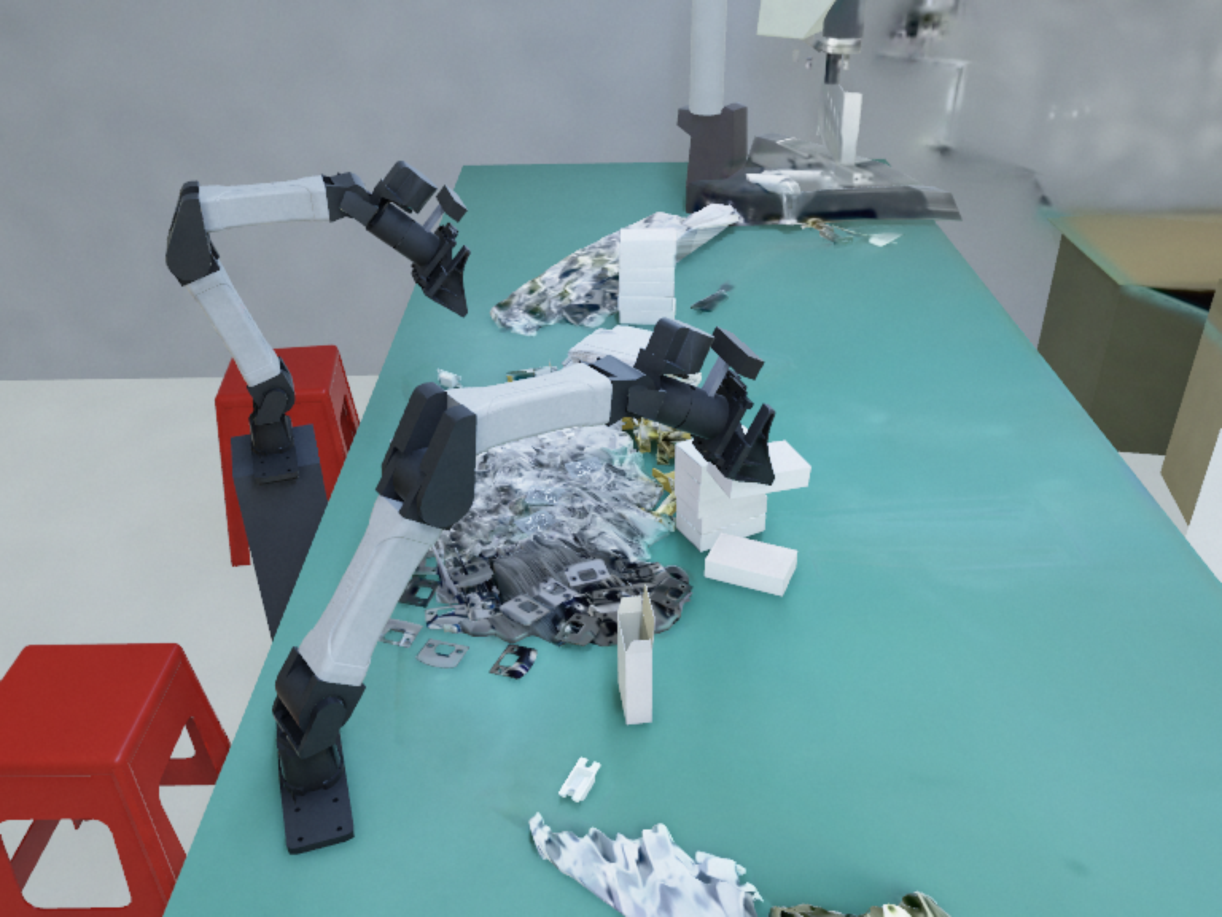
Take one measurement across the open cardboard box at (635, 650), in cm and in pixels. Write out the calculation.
Physical span: about 14.9 cm
Edge pixels: (635, 597), (635, 724)
Span in the image = 724 - 597 = 127 px
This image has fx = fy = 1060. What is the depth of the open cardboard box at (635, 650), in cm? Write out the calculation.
Distance = focal length * physical span / span in the image = 1060 * 14.9 / 127 = 124.4 cm
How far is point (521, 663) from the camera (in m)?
1.337
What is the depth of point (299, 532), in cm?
182.2
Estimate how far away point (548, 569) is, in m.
1.462
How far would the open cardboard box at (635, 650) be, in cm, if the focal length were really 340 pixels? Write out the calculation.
Distance = focal length * physical span / span in the image = 340 * 14.9 / 127 = 39.9 cm
